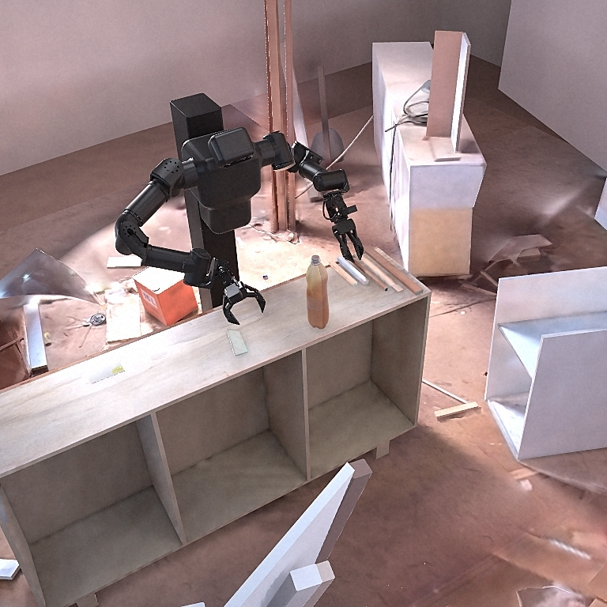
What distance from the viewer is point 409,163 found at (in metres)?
3.838

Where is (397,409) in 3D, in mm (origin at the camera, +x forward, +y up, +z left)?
(3444, -513, -456)

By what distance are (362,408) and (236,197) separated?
1.285 metres

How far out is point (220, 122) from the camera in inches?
109.16

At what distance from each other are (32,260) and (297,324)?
1487 millimetres

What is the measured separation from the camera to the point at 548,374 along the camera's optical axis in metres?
2.968

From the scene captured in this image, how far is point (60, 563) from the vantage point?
290.6 cm

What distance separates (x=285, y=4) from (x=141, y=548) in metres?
2.786

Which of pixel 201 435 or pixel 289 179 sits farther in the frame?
pixel 289 179

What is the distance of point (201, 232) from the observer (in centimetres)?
303.3

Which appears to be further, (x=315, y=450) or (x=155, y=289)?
(x=155, y=289)

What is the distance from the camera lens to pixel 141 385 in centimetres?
251.1

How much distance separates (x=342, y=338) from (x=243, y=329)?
727 millimetres

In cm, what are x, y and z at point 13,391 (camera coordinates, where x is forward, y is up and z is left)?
(251.6, -31.1, 102.4)

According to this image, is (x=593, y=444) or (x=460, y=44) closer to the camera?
(x=593, y=444)

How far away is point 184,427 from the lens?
3.092m

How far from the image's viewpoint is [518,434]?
11.204 ft
